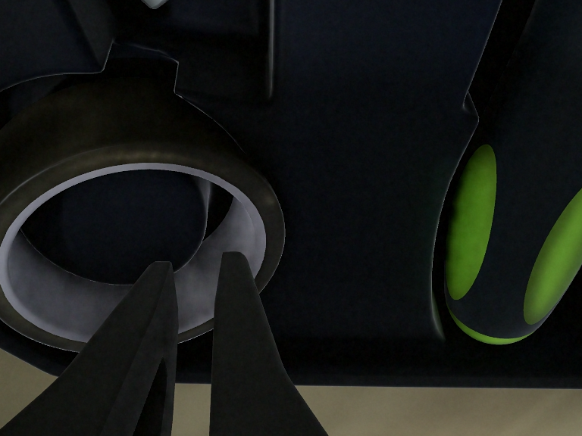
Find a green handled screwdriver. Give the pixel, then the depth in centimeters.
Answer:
(561, 185), 10.7 centimeters

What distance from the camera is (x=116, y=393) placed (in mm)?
73

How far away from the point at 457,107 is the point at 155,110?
0.045 metres

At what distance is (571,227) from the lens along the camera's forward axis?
11.2cm

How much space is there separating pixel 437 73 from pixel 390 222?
0.096 ft

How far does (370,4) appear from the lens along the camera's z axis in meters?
0.092

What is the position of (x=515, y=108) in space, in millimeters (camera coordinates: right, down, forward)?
(34, -17, 106)

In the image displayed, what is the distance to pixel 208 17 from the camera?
4.45 inches

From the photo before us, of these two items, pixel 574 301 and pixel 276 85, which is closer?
pixel 276 85

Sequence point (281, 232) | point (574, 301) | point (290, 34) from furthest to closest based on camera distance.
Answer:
point (574, 301)
point (281, 232)
point (290, 34)

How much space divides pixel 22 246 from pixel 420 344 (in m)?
0.079

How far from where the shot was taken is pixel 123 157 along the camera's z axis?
0.315ft

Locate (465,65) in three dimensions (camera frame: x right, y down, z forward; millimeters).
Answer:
(25, -22, 99)

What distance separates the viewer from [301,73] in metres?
0.098

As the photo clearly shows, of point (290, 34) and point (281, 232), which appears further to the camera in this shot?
point (281, 232)

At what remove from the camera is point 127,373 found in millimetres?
77

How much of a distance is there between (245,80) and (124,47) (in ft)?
0.066

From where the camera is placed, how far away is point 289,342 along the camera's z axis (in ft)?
0.453
